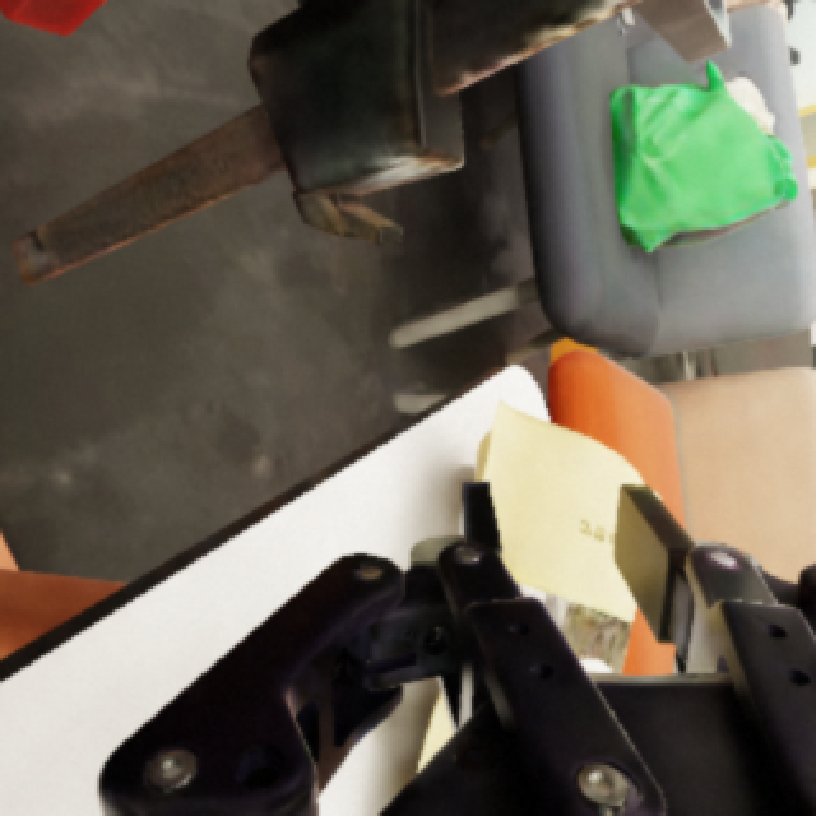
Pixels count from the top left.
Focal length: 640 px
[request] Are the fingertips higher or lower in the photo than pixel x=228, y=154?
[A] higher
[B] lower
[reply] [B] lower
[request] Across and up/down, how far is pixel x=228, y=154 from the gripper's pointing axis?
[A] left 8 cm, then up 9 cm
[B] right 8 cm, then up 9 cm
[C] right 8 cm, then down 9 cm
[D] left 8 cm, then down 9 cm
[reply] [A] left 8 cm, then up 9 cm
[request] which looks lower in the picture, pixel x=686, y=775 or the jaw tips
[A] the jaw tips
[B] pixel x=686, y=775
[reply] [B] pixel x=686, y=775
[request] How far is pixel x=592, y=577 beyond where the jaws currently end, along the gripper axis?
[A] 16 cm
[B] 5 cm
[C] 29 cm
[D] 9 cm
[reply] [B] 5 cm
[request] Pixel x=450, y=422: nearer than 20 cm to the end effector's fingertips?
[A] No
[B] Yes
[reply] [B] Yes
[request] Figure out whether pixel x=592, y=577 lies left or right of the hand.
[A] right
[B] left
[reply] [A] right
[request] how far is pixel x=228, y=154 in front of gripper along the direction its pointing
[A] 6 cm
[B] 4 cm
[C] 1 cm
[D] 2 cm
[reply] [D] 2 cm
